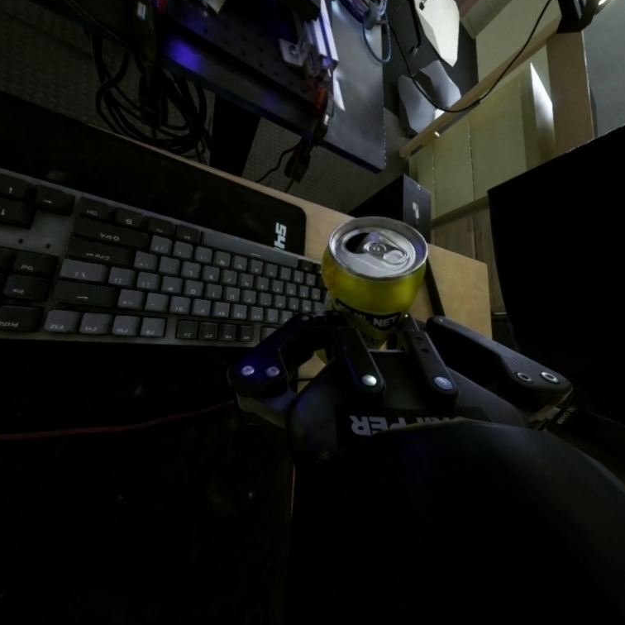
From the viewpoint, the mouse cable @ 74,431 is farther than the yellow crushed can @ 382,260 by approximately 3 inches.
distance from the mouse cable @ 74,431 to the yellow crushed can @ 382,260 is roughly 11 inches
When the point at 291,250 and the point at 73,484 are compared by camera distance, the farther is the point at 291,250.
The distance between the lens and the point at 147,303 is 7 inches.
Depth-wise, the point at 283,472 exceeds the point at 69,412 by 4 inches.
